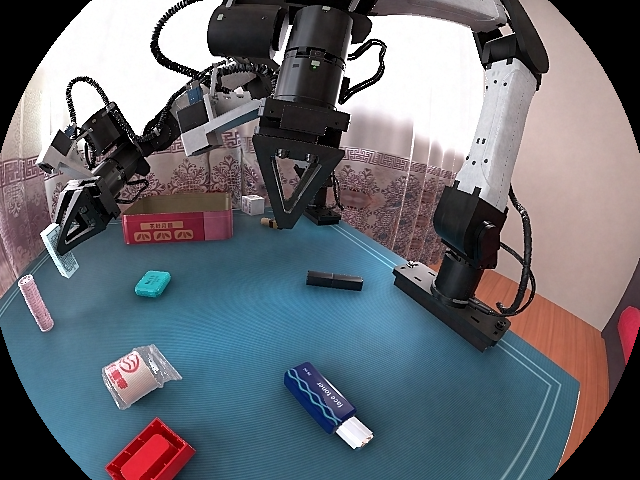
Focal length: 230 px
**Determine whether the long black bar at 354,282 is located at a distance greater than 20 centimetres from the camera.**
Yes

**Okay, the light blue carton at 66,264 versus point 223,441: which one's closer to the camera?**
Point 223,441

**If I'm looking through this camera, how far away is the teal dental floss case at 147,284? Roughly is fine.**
About 24 centimetres

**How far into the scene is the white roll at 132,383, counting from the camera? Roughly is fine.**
About 11 centimetres

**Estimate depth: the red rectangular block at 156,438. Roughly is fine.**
About 8 centimetres

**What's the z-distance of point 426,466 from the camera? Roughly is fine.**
About 10 centimetres

